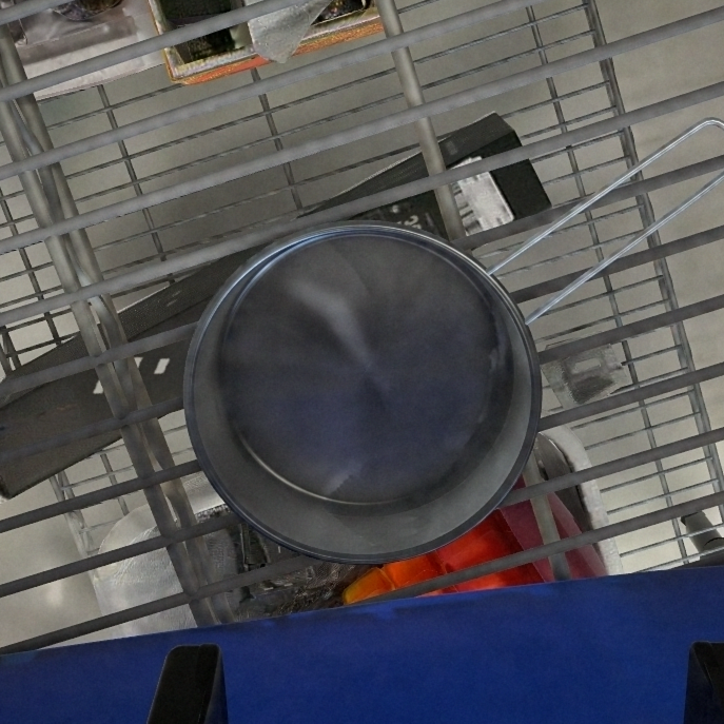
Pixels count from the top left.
TCP lateral offset to the silver pan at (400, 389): Left 0.8 cm
the silver pan forward distance from tips along the approach axis: 17.6 cm
forward end effector travel left to the spot at (539, 392): 15.1 cm
the spot at (23, 643) depth: 36.9 cm
the spot at (23, 643) left-right relation to gripper: Left
